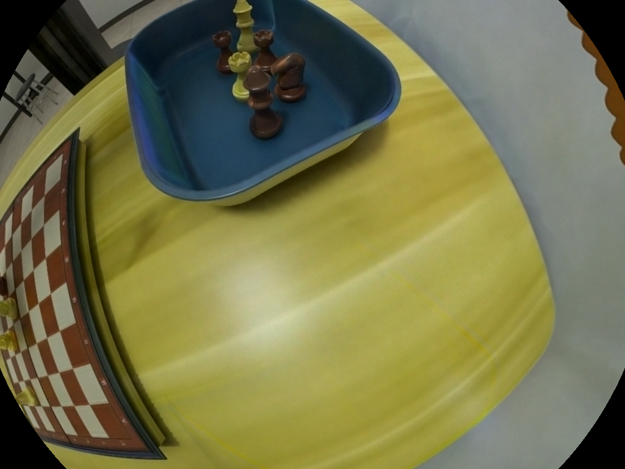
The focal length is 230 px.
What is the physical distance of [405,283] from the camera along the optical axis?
0.154m

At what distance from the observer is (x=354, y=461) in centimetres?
12.6

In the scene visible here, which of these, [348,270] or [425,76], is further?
[425,76]

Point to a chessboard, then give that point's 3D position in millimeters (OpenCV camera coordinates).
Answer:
(113, 408), at (-158, 138, 100)

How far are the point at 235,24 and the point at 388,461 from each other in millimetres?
473

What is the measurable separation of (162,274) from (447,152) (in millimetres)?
254

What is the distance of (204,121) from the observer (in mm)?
167

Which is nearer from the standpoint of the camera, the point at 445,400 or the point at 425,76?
the point at 445,400

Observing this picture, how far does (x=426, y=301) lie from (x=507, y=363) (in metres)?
0.127

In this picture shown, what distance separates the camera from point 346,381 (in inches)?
5.53

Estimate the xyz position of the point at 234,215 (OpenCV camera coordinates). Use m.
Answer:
(-0.055, -0.013, 0.157)

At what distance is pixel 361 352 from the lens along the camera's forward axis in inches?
5.70

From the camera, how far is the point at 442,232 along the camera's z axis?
16.2cm

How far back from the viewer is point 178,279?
0.483 ft

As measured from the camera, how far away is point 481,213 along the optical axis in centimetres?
16.8

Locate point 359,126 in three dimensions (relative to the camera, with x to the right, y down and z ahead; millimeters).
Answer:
(23, -54, 107)

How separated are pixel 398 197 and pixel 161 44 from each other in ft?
0.951

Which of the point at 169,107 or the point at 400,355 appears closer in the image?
the point at 400,355
